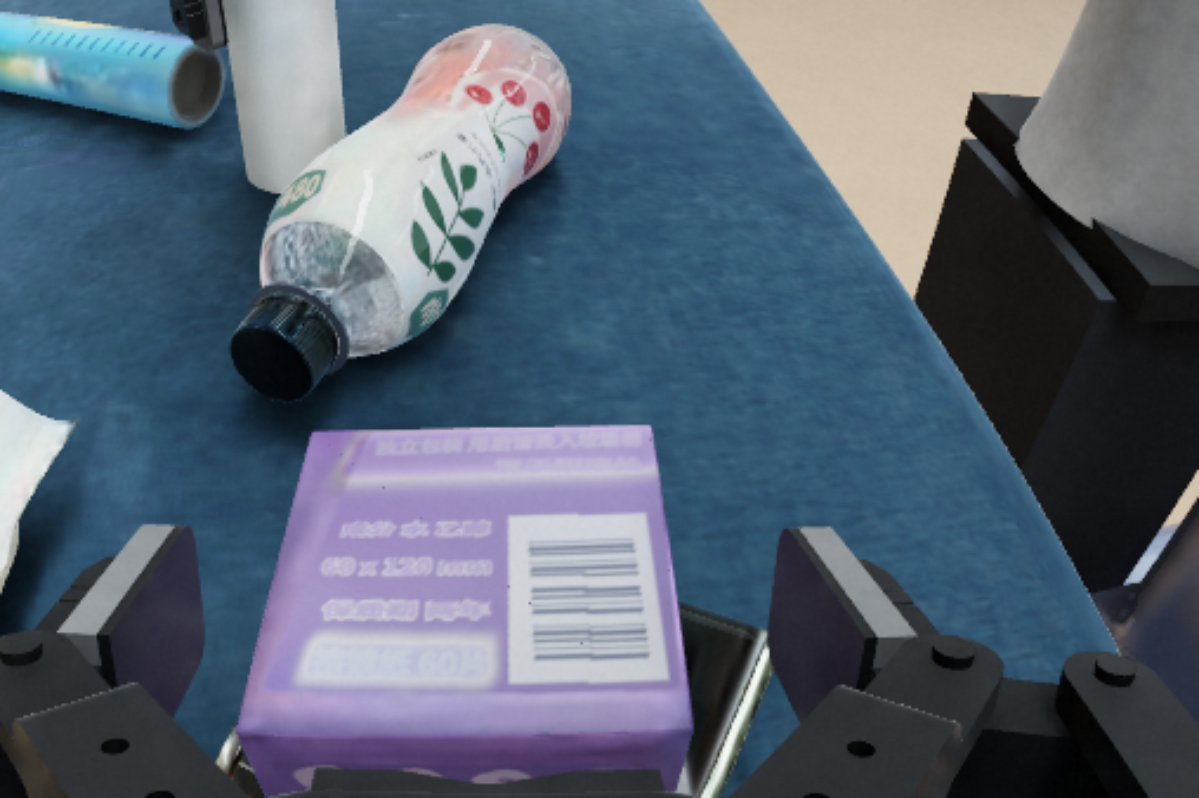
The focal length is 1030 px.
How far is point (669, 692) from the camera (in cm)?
15.3
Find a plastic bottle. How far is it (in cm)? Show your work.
Pixel: (426, 180)
Edges: (346, 137), (481, 246)
Size in pixels = sqrt((481 - 346)**2 + (246 - 137)**2) = 174 px
Real size ~ 6.0 cm
Distance from the camera = focal length * real size / size in pixels = 1030 * 6.0 / 174 = 35.5 cm
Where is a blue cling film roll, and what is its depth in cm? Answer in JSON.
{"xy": [5, 43], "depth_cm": 48.6}
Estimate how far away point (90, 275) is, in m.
0.395
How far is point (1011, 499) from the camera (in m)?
0.307
